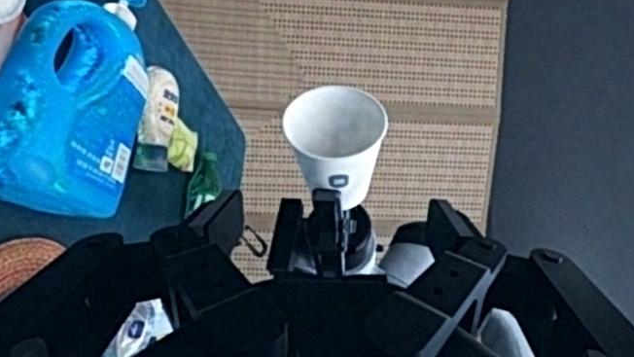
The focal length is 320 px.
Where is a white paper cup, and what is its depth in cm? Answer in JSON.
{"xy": [329, 138], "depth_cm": 27.6}
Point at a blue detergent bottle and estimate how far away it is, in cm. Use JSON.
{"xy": [33, 117], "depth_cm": 26.2}
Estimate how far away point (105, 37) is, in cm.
34.6
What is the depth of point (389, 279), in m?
0.422
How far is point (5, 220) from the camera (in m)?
0.301
